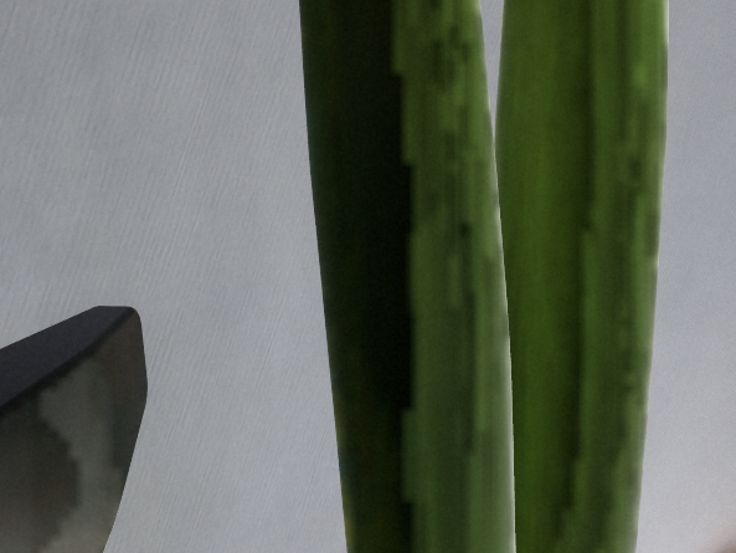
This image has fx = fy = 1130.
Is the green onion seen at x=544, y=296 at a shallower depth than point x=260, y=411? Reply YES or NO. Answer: YES
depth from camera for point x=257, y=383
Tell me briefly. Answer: Measured from the camera, point x=257, y=383 is 21.8cm away.
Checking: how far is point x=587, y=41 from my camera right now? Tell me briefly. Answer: Judging by eye, point x=587, y=41 is 11.2cm from the camera.
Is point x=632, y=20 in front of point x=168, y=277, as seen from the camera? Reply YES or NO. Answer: YES
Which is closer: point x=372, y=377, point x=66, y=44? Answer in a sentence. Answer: Of point x=372, y=377 and point x=66, y=44, the one in front from the camera's view is point x=372, y=377.
